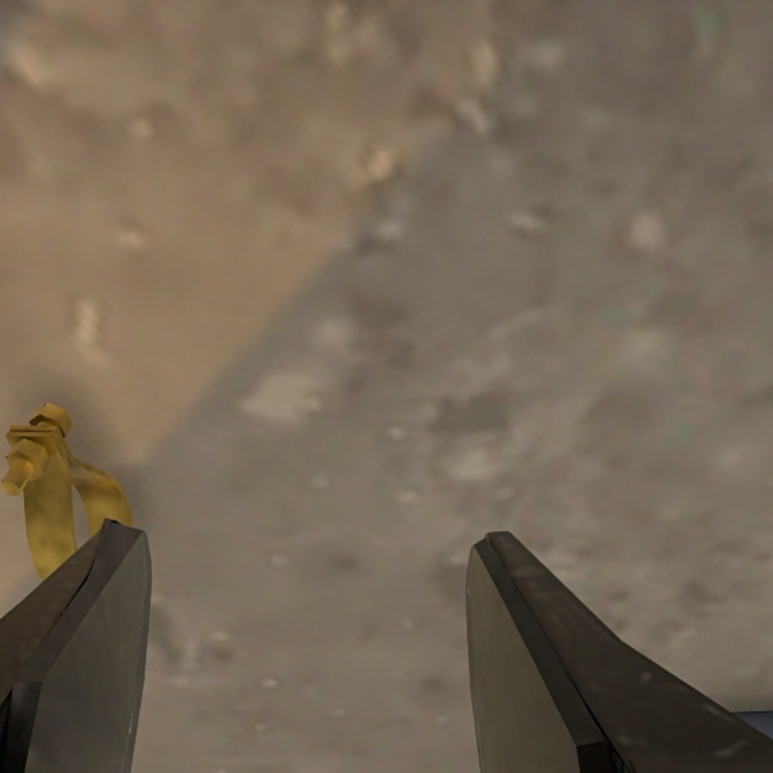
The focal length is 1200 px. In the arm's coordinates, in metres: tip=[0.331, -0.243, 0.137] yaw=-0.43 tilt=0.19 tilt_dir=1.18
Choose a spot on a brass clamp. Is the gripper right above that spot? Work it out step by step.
Brass clamp: at (47, 460)
Spot straight below the gripper: (314, 81)
Error right in the picture: about -0.057 m
Error up in the picture: about -0.079 m
Picture right, in the arm's axes = (cos(yaw), sin(yaw)) = (cos(-0.43), sin(-0.43)) = (0.909, -0.417)
Picture up, in the arm's axes = (-sin(yaw), cos(yaw)) = (0.417, 0.909)
Move = error right * picture right + error up * picture up = -0.057 * (0.909, -0.417) + (-0.079) * (0.417, 0.909) = (-0.085, -0.048) m
Target = tip + move = (0.331, -0.243) + (-0.085, -0.048) = (0.246, -0.291) m
Distance to move = sqrt((-0.085)^2 + (-0.048)^2) = 0.098 m
Lined up (within 0.02 m)? 0.098 >= 0.02, so no
